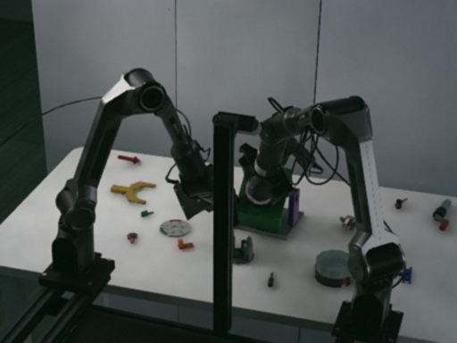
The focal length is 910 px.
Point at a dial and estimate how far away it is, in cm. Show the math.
Position in the image: (183, 231)
Opposite edges: (159, 228), (190, 228)
Size in pixels = 190 - 159 = 31 px
Actual size ~ 7.4 cm
Distance from the camera = focal length * actual size / size in pixels = 910 * 7.4 / 31 = 217.2 cm
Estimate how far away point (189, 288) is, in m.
1.965
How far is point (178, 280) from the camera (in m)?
1.988
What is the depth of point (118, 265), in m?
2.038
